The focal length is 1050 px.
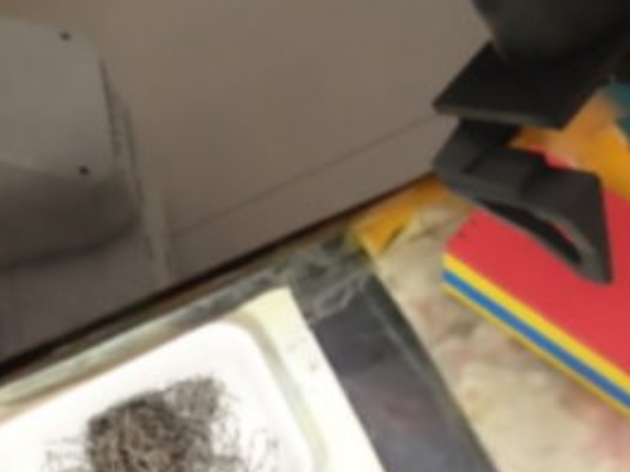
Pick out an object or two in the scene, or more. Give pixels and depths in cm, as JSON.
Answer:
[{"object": "white tray", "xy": [8, 466], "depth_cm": 54.5}, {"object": "dark grey strip", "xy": [437, 461], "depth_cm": 53.3}]

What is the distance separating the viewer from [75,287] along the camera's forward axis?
1146mm

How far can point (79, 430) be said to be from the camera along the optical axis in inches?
21.72

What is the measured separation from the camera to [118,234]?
116.4 cm

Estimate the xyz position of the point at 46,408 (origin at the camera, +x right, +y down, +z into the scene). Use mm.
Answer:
(-139, 90, 535)

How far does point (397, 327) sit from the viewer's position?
0.569 metres

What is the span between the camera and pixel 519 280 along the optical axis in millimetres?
522

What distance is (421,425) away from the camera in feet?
1.779

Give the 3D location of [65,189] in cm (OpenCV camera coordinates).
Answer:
(-25.6, -4.7, 106.9)

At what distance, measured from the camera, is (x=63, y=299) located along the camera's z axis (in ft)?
3.738

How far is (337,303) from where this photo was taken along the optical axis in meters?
0.578
